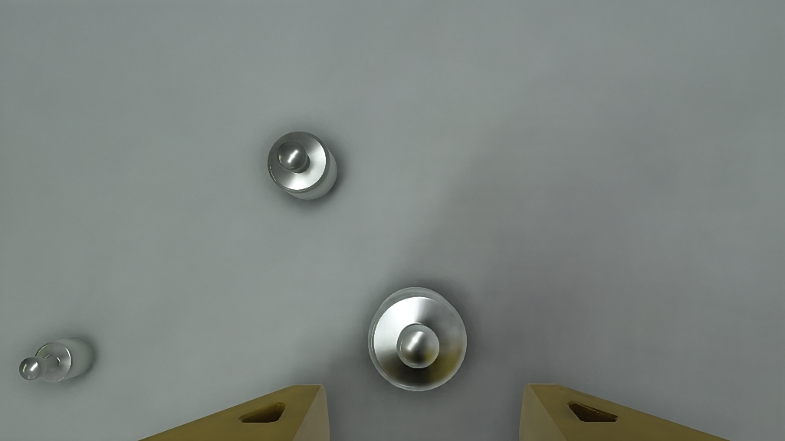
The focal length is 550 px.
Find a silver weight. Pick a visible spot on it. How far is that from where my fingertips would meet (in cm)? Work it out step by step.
Where the fingertips would meet: at (423, 409), depth ≈ 9.2 cm
Silver weight: at (431, 344), depth ≈ 10.0 cm
Ahead = object depth − fingertip depth = 10.0 − 9.2 = 0.8 cm
Right of the fingertips ≈ 0.2 cm
Down from the fingertips ≈ -0.9 cm
Straight-line distance = √(ahead² + right² + down²) = √(0.8² + 0.2² + (-0.9)²) = 1.2 cm
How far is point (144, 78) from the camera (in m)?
0.13
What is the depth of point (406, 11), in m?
0.13
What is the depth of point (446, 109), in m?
0.13
